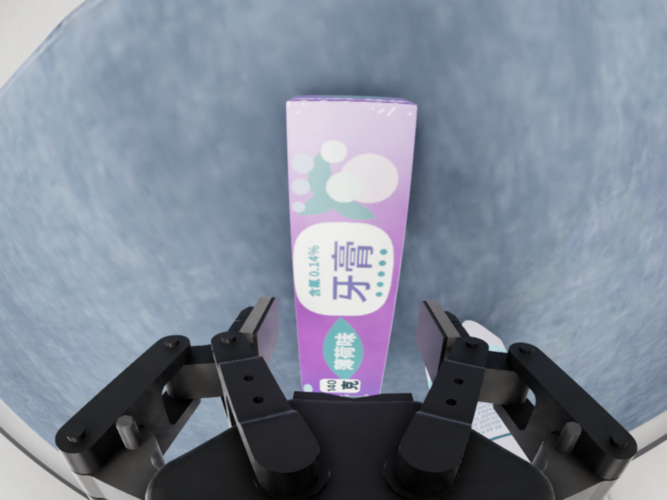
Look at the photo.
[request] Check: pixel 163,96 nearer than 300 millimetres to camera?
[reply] Yep
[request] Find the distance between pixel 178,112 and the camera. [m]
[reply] About 0.160 metres
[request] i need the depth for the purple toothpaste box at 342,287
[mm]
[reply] About 169 millimetres
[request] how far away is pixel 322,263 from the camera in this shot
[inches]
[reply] About 6.4 inches
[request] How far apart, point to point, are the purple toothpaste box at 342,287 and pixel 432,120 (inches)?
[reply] About 3.9 inches
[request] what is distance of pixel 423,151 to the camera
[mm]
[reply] About 169 millimetres
